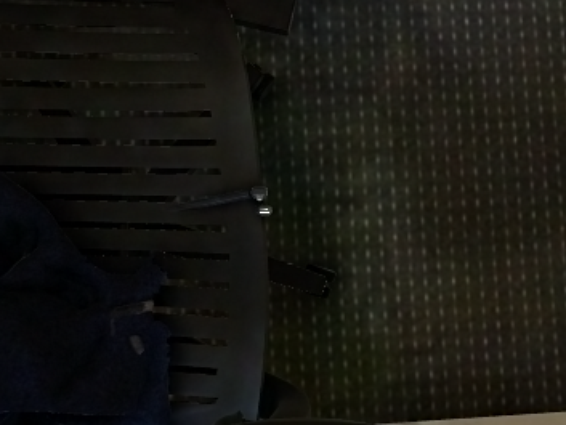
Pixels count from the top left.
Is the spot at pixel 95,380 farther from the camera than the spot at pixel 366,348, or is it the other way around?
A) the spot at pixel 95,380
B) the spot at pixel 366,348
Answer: B
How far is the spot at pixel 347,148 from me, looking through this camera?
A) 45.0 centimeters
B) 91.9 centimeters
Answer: B
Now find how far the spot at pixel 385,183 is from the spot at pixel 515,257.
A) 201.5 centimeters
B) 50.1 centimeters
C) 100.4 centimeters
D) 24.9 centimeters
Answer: D
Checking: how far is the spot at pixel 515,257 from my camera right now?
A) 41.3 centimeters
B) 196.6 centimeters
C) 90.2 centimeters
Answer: C
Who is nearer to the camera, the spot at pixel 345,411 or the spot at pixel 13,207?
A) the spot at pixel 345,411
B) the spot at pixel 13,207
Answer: B
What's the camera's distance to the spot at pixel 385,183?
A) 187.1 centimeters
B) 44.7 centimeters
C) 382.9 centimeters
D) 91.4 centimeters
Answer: D
